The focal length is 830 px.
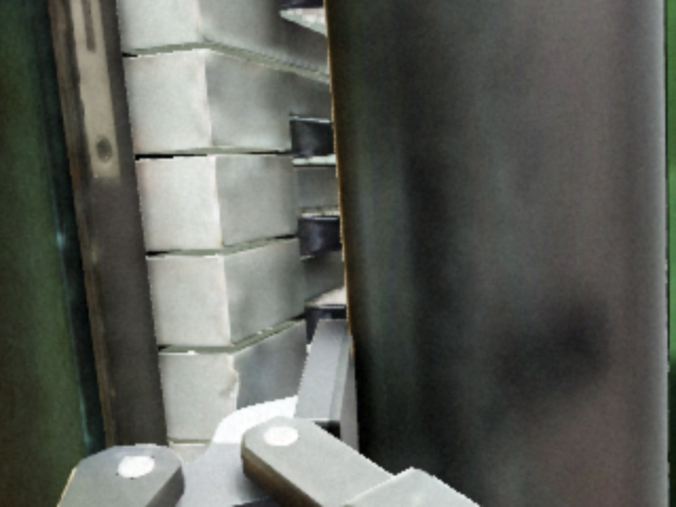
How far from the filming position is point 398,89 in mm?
139

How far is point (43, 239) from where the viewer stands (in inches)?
7.39

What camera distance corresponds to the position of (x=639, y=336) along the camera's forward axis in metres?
0.163

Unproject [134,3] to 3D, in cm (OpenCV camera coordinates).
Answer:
(-4.7, -5.8, 20.2)

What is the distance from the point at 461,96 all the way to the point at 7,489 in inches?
5.61

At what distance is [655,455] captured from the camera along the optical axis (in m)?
0.171

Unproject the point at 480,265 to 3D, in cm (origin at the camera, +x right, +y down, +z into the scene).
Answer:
(2.5, 0.2, 14.2)

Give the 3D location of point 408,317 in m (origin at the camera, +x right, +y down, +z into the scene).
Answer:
(0.013, 0.011, 0.143)

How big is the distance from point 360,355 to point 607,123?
6.2 cm

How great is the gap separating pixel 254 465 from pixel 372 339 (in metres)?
0.042

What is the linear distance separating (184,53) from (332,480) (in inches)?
5.02

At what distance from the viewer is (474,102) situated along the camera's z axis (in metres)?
0.140

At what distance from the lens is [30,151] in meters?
0.186

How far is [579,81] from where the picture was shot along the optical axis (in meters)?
0.147

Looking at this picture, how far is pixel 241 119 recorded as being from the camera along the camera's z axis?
8.38 inches

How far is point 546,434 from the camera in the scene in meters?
0.148
